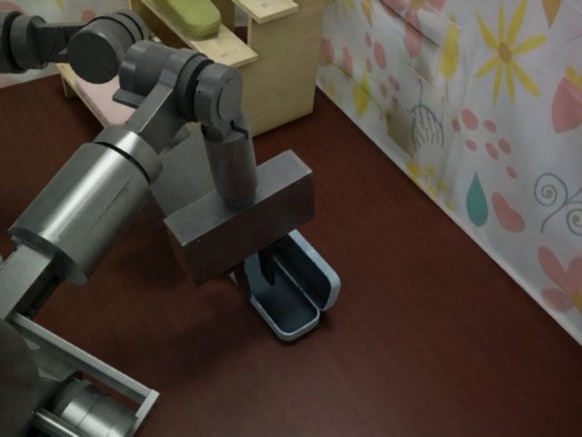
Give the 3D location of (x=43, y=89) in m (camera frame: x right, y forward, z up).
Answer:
(-0.428, 1.185, 0.222)

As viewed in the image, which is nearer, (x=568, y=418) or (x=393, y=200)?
(x=568, y=418)

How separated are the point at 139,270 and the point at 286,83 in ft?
1.283

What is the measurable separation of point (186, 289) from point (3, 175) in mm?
359

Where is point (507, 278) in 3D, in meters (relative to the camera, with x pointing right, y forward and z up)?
(0.306, 0.966, -0.084)

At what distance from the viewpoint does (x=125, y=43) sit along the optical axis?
751 mm

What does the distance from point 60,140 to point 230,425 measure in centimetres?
56.4

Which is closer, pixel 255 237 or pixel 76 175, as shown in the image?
pixel 76 175

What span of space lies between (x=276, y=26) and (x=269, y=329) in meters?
0.444

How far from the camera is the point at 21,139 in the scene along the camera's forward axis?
1094 millimetres

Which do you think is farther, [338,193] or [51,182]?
[338,193]

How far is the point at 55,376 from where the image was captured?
0.462 m

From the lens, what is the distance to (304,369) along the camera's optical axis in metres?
0.844

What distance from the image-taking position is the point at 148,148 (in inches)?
22.40

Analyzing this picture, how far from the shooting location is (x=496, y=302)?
93.5cm

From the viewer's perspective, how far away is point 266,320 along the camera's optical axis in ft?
2.885

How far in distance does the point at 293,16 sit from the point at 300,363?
1.666 feet

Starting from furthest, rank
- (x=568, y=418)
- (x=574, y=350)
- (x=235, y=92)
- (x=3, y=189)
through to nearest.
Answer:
(x=3, y=189) → (x=574, y=350) → (x=568, y=418) → (x=235, y=92)

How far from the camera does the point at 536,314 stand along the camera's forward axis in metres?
0.926

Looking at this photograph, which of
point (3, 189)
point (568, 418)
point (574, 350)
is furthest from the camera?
point (3, 189)

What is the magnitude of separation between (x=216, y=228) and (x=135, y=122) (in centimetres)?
16.9

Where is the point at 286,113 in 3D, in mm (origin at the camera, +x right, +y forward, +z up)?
(-7, 1152, 176)

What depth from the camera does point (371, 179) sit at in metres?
1.086
